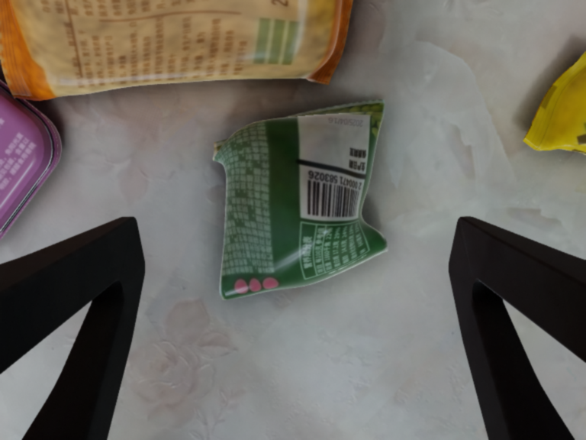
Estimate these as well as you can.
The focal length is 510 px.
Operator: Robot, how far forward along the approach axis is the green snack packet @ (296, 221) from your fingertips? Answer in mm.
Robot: 36 mm
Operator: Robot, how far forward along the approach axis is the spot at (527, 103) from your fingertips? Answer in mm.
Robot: 77 mm
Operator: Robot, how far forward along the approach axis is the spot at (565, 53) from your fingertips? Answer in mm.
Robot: 83 mm
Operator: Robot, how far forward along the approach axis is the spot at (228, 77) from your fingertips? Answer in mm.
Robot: 64 mm
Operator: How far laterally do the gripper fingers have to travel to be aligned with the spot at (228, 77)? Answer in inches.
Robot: Left 0.8 in
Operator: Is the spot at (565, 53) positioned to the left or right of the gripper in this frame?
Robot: Right
